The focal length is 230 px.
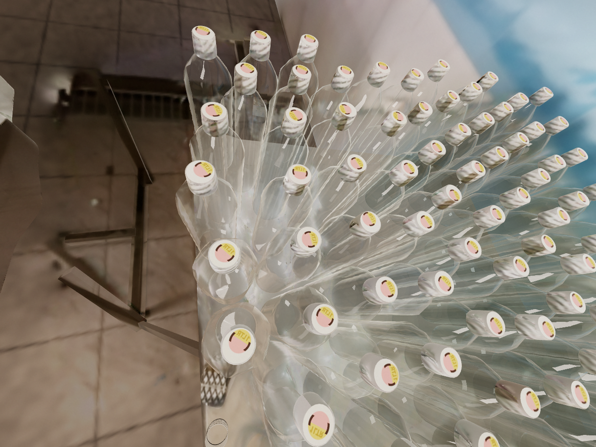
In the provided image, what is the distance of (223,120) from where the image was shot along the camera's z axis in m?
0.249

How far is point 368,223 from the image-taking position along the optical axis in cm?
25.8

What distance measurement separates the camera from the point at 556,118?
1.490ft

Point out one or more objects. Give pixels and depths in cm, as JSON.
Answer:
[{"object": "water bottle", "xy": [240, 344], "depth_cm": 18.3}]

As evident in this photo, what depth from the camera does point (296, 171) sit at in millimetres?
249

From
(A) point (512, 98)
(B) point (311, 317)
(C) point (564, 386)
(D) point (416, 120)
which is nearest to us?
(B) point (311, 317)

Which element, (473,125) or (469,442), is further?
(473,125)

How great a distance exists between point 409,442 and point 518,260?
0.254 metres

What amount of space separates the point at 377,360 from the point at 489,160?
37.5cm

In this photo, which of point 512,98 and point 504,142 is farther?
point 512,98

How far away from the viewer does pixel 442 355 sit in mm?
229

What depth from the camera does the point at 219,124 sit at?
0.819ft

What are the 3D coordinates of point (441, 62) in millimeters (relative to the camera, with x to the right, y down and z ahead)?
(262, -295, 417)

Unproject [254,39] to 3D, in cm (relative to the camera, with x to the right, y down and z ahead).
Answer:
(-5.9, -25.1, 31.0)

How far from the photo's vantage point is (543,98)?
47.2 cm

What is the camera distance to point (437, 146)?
33.3 cm

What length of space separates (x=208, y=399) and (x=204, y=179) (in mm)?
359

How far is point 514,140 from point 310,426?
0.533 metres
